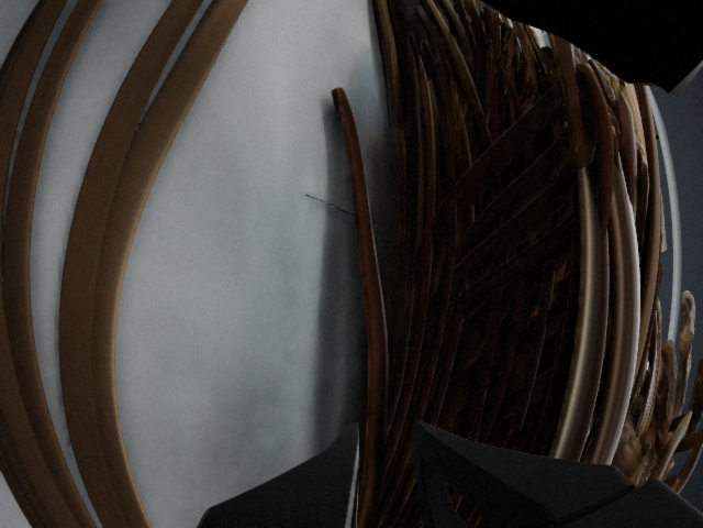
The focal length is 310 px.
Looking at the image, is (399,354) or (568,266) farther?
(399,354)

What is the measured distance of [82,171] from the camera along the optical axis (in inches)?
3.60

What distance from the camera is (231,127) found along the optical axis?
0.12 m

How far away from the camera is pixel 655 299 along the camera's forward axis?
101 millimetres

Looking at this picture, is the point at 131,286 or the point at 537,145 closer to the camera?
the point at 131,286

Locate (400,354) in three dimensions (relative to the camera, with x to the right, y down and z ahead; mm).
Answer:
(24, 44, 144)

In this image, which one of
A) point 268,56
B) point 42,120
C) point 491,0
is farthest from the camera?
point 268,56

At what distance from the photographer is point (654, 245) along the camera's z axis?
9.4 cm

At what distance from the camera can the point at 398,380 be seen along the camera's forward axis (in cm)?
14.5

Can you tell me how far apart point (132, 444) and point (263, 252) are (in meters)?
0.11

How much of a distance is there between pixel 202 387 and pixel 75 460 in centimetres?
8.7

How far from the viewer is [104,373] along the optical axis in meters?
0.09

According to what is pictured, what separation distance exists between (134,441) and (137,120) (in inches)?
5.60

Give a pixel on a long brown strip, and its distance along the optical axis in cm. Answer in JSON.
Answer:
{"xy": [376, 369], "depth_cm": 12.2}

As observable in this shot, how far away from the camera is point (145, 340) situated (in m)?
0.11

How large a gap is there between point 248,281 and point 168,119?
8.0 centimetres

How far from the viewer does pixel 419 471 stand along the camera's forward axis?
82mm

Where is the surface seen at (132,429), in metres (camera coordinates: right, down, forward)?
(-0.099, 0.075, 0.100)
